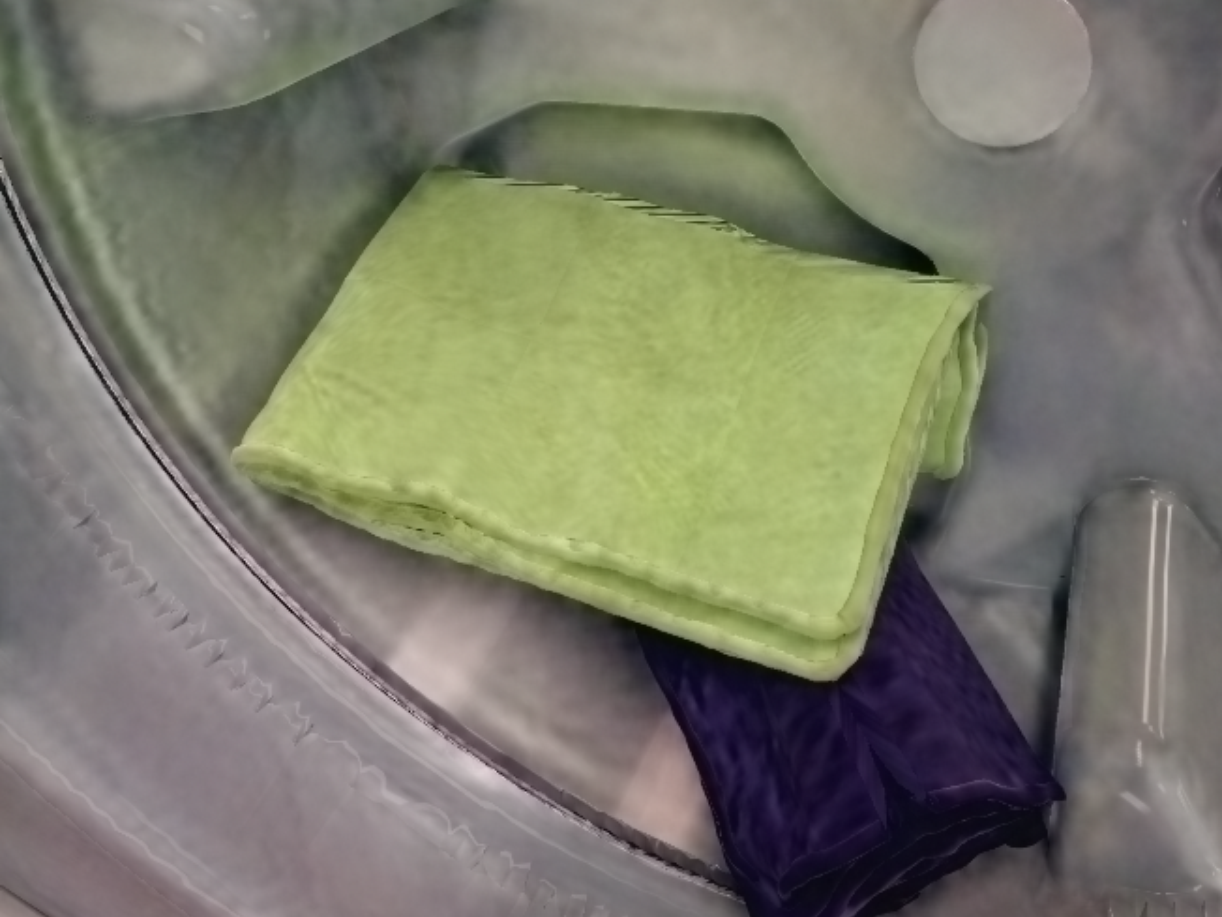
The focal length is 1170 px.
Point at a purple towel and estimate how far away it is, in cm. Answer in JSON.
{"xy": [872, 829], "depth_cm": 15.6}
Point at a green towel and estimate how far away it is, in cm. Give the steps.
Pixel: (670, 398)
Edges: (335, 294), (912, 488)
Size in pixels = √((912 - 335)² + (488 - 294)²) = 609 px
Physical size ≈ 9.6 cm
Distance = focal length × physical size / size in pixels = 1170 × 9.6 / 609 = 18.4 cm
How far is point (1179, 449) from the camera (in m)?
0.200
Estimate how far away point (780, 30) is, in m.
0.183
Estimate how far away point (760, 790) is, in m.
0.175
